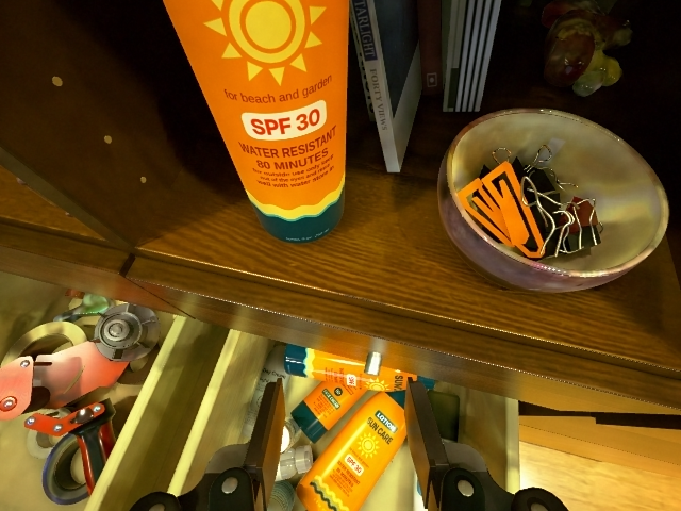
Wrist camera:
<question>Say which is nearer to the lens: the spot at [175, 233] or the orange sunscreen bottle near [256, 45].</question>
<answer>orange sunscreen bottle near [256, 45]</answer>
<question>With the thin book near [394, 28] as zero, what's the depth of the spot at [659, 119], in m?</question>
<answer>0.060</answer>
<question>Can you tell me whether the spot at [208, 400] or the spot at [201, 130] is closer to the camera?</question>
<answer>spot at [201, 130]</answer>
